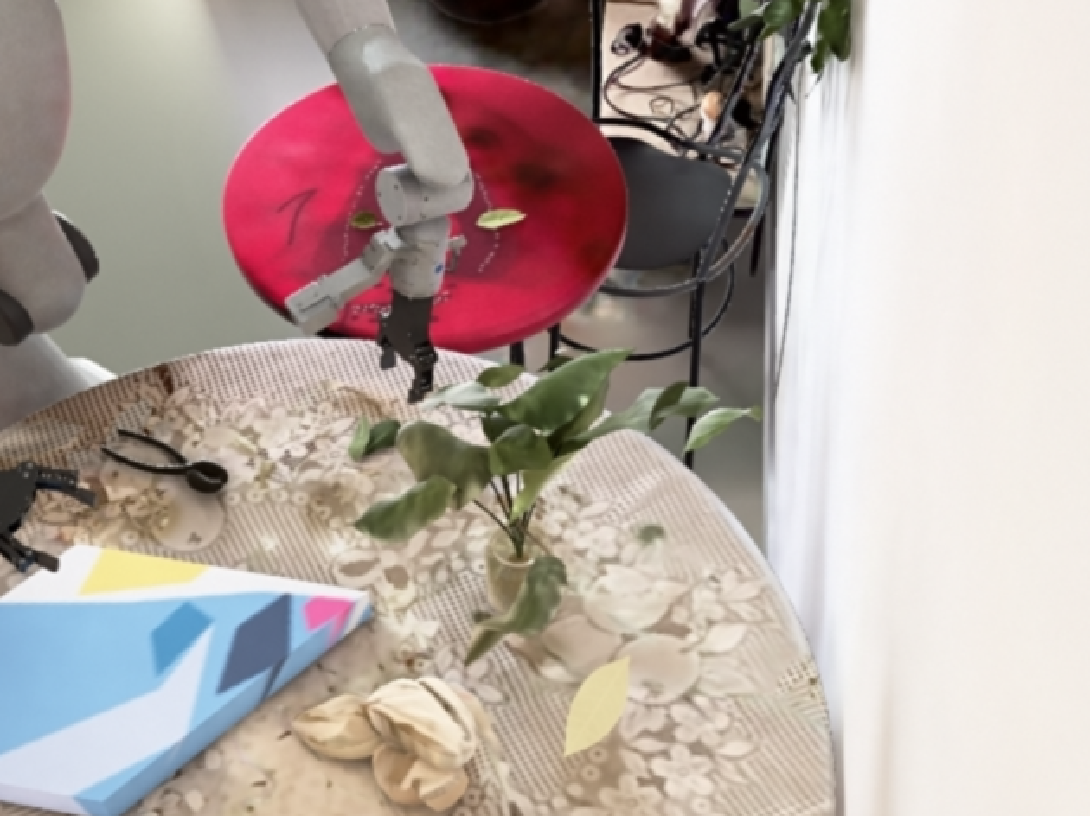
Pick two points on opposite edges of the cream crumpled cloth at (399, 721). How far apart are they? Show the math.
True span: about 10.8 cm
Opposite edges: (372, 764), (428, 677)
Span in the image = sqrt((428 - 372)^2 + (764 - 677)^2) = 103 px
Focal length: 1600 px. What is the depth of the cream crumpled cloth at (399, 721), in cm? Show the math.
Depth = focal length * true span / span in the image = 1600 * 10.8 / 103 = 167.8 cm
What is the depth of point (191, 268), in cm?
315.9
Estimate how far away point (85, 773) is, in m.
1.61
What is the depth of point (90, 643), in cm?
168.9
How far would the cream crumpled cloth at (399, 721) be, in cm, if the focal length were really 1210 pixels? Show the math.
Depth = focal length * true span / span in the image = 1210 * 10.8 / 103 = 126.9 cm
